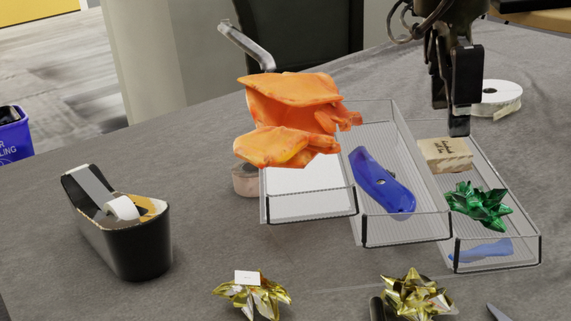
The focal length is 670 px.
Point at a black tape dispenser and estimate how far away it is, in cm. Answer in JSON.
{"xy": [131, 259], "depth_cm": 60.1}
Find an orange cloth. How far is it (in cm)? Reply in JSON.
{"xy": [281, 101], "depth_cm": 64.2}
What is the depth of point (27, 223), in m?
0.743
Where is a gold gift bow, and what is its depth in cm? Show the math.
Pixel: (416, 293)
Edge pixels: (380, 294), (445, 294)
Apparent size = 445 − 380 = 65 px
Physical size ≈ 5.1 cm
Distance = focal length × physical size / apparent size = 670 × 5.1 / 65 = 52.6 cm
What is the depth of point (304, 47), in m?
1.960
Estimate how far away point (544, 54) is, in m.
1.040
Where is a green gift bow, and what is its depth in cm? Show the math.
Pixel: (468, 201)
Edge pixels: (449, 191), (510, 213)
Apparent size = √((510 − 449)² + (213 − 191)²) = 65 px
Physical size ≈ 5.8 cm
Distance = focal length × physical size / apparent size = 670 × 5.8 / 65 = 59.8 cm
